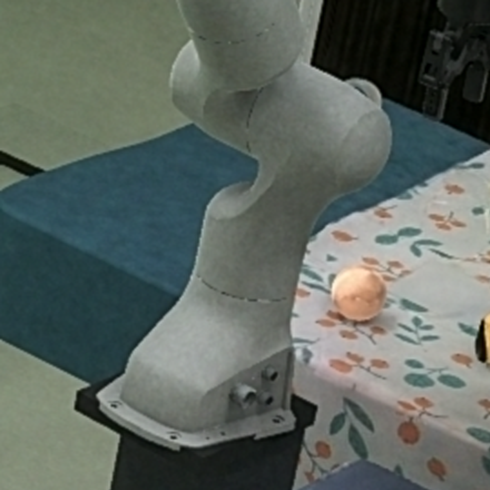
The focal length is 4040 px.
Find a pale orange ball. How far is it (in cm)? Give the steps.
Pixel: (349, 293)
Edge pixels: (359, 264), (359, 321)
Size in the image = 321 − 264 = 57 px
Actual size ≈ 6.4 cm
Depth = focal length × actual size / size in the image = 4040 × 6.4 / 57 = 453.6 cm
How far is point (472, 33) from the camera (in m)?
4.41
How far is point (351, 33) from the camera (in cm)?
536.3
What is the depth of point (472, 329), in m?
4.64
